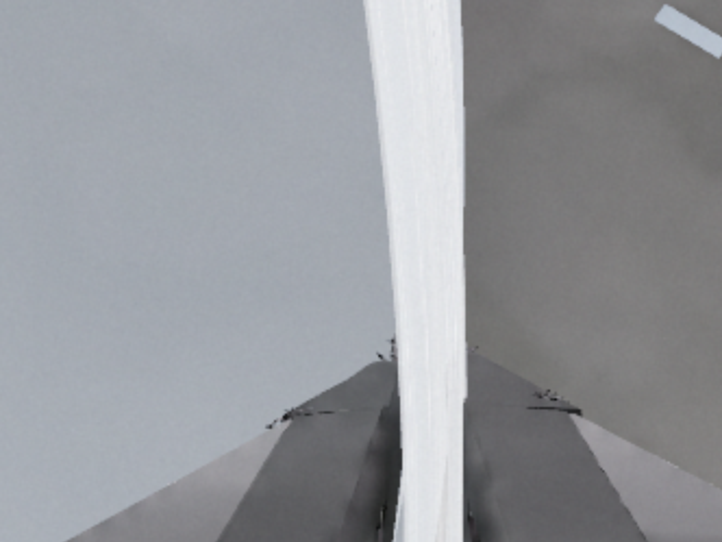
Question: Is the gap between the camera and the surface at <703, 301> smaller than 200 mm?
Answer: no

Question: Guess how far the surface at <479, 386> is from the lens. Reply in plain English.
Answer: I'd estimate 142 mm.

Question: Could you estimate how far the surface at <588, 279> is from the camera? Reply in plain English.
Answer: I'd estimate 333 mm.

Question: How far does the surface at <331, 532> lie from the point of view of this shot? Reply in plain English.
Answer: Estimated at 99 mm.

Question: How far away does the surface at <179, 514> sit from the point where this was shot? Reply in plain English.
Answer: It's 105 mm away.

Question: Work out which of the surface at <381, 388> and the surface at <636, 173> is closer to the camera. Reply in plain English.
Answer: Going with the surface at <381, 388>.

